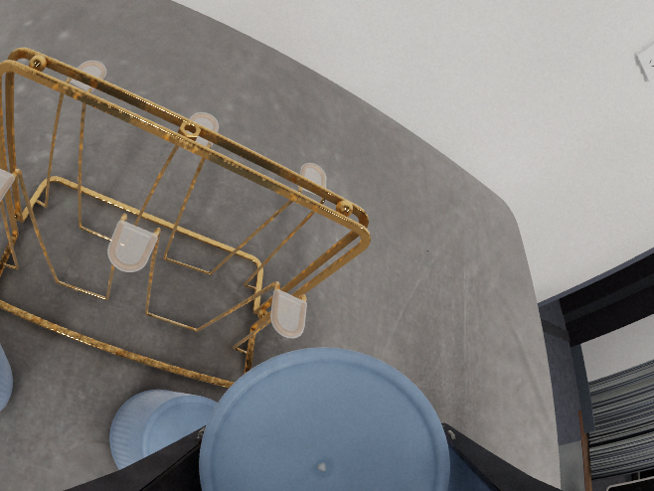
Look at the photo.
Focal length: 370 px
<question>how far is it the blue cup @ column 378, row 472 to the spot at column 40, row 356
Give it in cm. Round it. Say it as you would aloud.</question>
<answer>twenty-seven centimetres</answer>
<question>Find which of the spot at column 74, row 327 and the blue cup @ column 378, row 472 lies farther from the camera.</question>
<answer>the spot at column 74, row 327</answer>
<question>Given 30 centimetres, is the gold cup rack @ column 137, row 250 nearer the camera than that? (yes/no)</question>
<answer>yes</answer>
